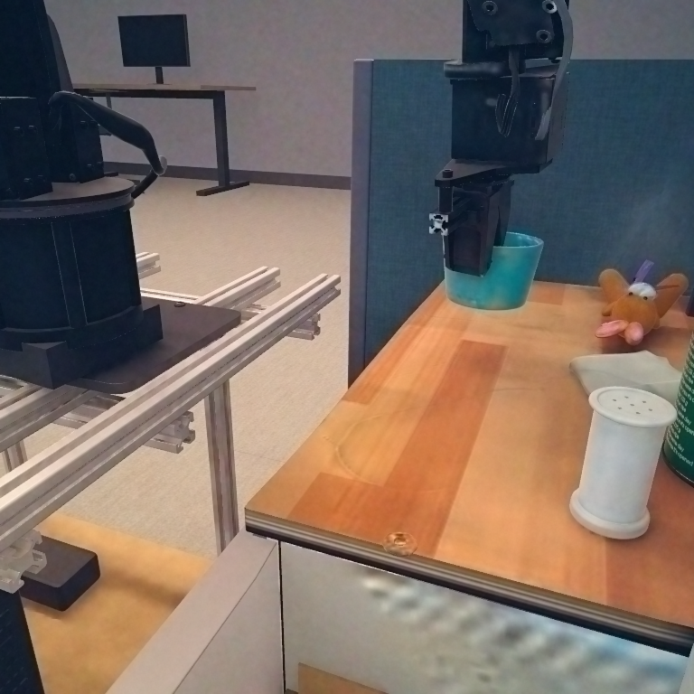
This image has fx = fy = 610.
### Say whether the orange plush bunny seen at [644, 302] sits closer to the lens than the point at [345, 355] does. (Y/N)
Y

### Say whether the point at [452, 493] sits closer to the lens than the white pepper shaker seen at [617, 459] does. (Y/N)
N

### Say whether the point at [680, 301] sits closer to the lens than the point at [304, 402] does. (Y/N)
Y

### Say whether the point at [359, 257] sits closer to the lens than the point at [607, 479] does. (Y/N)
N

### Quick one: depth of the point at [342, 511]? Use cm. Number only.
24.5

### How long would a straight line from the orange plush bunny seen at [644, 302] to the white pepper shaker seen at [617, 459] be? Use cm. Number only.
22.7

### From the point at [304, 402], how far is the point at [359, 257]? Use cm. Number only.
87.4

